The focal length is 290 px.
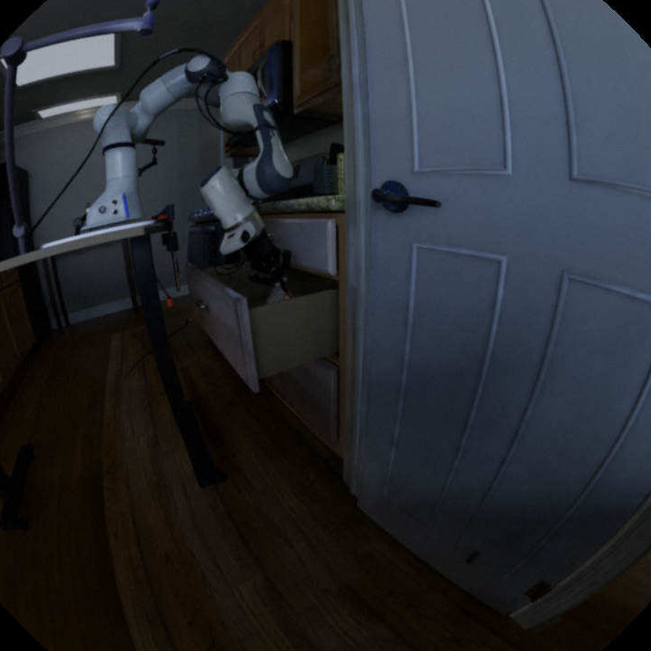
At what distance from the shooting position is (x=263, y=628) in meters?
0.45

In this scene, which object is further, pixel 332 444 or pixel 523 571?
pixel 332 444

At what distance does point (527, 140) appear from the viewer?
10.16 inches

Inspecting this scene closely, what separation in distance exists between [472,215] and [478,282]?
9.7 centimetres

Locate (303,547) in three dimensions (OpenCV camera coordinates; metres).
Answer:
(-0.065, 0.662, 0.706)

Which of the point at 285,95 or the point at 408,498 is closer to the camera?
the point at 408,498

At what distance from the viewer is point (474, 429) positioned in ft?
1.44

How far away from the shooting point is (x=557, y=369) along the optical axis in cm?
30.7

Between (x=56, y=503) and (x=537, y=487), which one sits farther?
(x=56, y=503)

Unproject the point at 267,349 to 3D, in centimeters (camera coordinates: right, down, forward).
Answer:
(-13.9, 5.7, 69.6)

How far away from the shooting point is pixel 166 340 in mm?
773

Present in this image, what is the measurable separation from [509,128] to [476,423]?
0.45 metres

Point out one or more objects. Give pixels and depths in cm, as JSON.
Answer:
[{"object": "cabinet door", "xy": [313, 59], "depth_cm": 93.1}]

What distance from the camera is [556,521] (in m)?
0.31

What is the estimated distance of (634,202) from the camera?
0.576ft

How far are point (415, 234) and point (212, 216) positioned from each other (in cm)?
102.3

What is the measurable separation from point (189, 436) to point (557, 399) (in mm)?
1028

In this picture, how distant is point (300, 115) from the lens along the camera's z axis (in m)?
1.22
